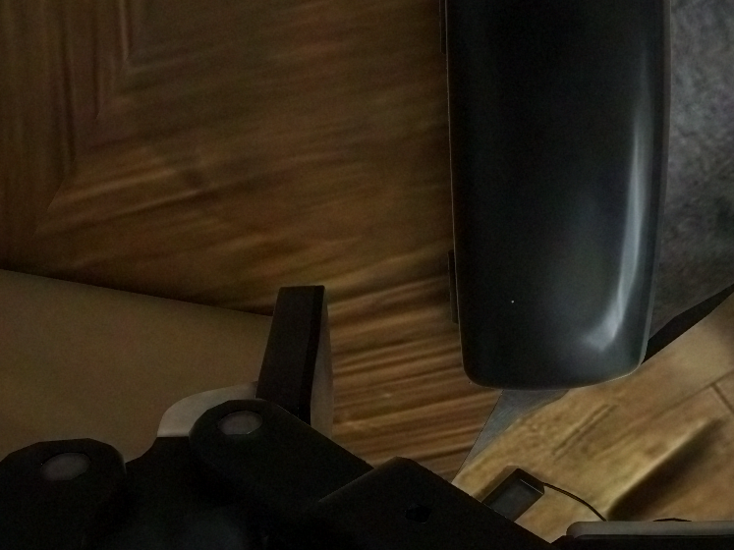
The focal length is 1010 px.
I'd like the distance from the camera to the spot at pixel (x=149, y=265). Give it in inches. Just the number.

13.7

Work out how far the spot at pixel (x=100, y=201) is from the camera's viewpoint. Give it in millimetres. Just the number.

339

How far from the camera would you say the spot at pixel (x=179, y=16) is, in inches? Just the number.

12.2

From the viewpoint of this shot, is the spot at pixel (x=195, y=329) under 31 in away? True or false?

True.

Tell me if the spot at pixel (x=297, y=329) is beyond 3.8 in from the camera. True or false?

True.

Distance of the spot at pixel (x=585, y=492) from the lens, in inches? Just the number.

59.6

